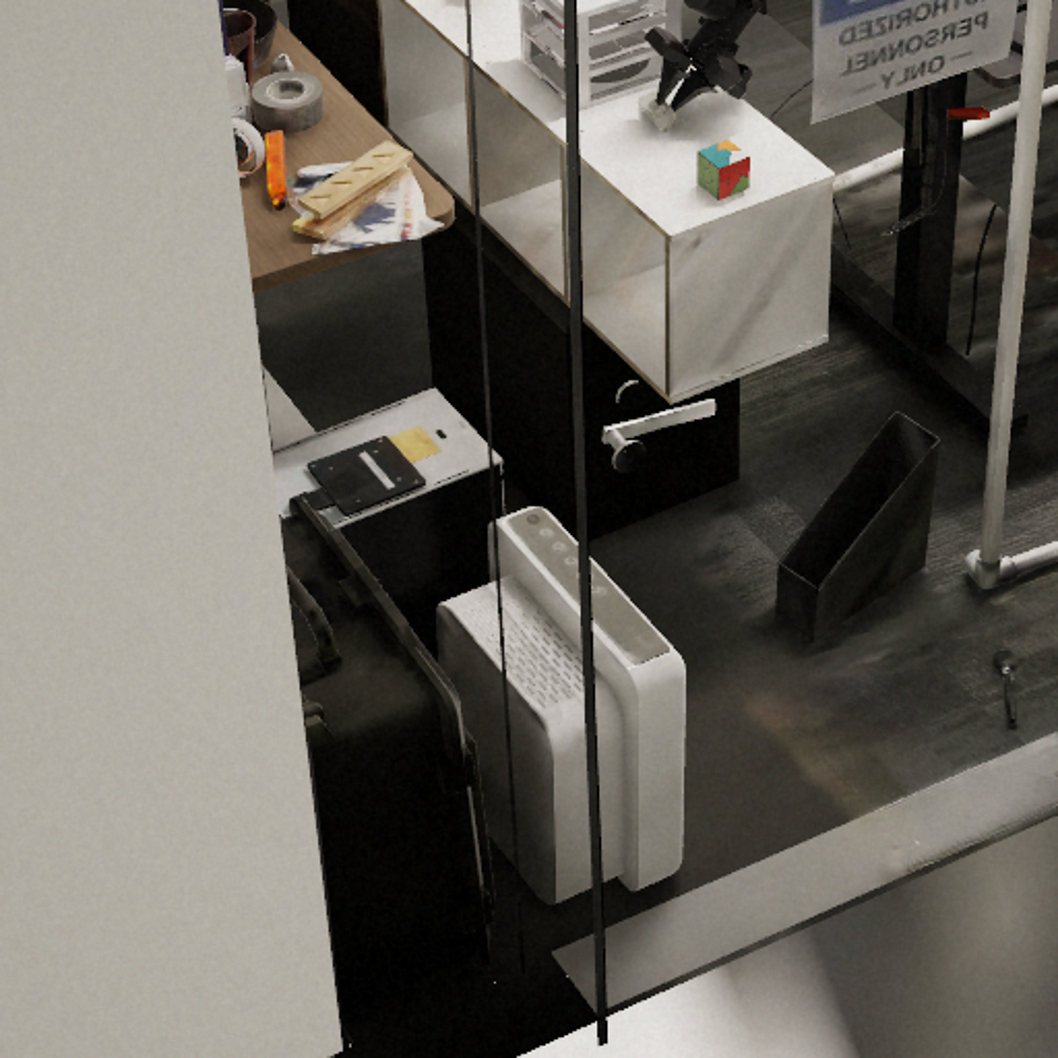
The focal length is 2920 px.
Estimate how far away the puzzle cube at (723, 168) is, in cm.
445.7
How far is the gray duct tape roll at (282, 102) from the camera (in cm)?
466.4
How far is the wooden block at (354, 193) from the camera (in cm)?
447.7
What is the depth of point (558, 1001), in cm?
420.7
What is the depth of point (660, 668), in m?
4.073
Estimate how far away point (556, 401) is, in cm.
479.6
